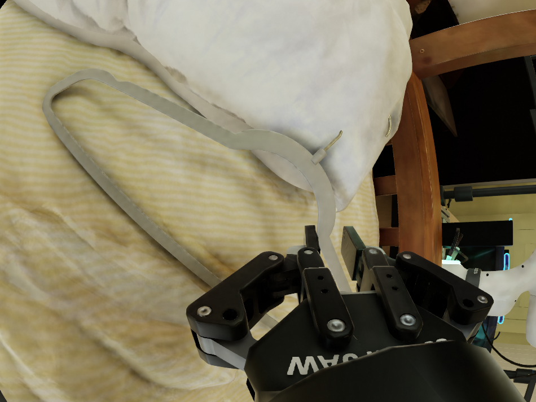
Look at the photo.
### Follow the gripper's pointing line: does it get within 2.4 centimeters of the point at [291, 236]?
Nope.

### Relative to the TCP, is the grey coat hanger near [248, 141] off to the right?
Nope.

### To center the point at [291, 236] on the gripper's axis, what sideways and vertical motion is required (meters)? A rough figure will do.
To center the point at [291, 236] on the tool axis, the gripper moves 0.02 meters to the left and 0.04 meters down.

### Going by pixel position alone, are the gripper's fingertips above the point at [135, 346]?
Yep.

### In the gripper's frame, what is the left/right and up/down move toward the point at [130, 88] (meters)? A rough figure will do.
Shift 0.15 meters to the left and 0.12 meters up.

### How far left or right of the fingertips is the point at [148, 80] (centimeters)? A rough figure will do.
Should be 17 centimeters to the left.

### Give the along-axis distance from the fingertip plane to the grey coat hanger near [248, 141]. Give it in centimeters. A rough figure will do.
Looks like 3 centimeters.

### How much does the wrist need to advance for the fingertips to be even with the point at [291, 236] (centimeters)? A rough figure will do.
Close to 10 centimeters.

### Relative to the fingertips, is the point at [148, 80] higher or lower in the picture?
In the picture, the point at [148, 80] appears higher than the fingertips.

